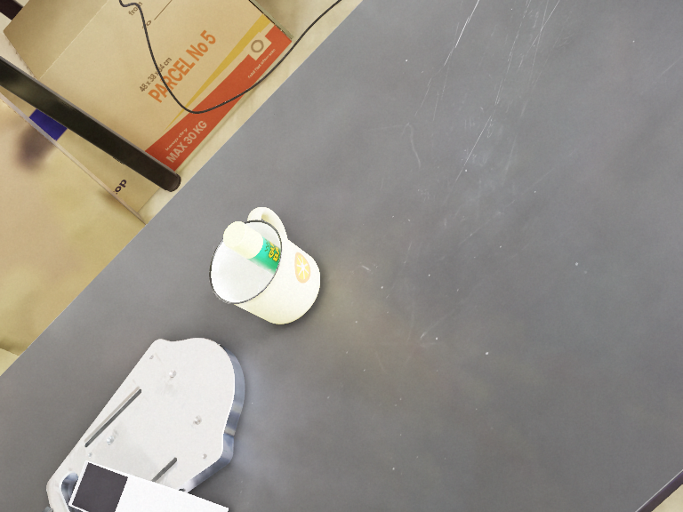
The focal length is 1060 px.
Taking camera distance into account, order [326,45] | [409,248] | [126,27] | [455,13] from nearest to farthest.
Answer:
[409,248] → [455,13] → [326,45] → [126,27]

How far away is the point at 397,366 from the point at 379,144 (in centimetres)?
27.1

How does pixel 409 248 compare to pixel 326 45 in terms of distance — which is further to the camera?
pixel 326 45

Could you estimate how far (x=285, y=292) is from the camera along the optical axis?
1.120 m

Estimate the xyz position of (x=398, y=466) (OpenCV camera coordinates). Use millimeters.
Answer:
(56, 204, 1030)

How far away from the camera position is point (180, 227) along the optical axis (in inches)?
52.33

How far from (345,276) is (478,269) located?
6.28 inches

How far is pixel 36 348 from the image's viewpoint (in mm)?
1389

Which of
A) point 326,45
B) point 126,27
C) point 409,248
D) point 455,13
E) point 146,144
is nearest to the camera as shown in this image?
point 409,248

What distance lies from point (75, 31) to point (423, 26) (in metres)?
1.160

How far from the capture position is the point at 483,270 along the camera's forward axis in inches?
41.88

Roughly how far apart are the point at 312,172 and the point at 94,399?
384 mm

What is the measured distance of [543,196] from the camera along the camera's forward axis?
3.474ft

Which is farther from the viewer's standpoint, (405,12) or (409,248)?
(405,12)

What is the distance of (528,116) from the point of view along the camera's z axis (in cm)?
110.7

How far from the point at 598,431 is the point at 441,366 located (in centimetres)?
17.6

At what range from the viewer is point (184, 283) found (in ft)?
4.221

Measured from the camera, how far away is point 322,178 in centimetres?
123.0

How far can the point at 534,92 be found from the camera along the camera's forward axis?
1.114 meters

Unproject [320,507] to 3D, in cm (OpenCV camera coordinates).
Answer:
(-2.1, 25.0, 106.1)

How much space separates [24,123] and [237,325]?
1.127 metres

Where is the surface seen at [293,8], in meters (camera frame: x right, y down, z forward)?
(-0.112, -0.583, 2.507)

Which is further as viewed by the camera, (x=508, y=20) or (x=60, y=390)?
(x=60, y=390)
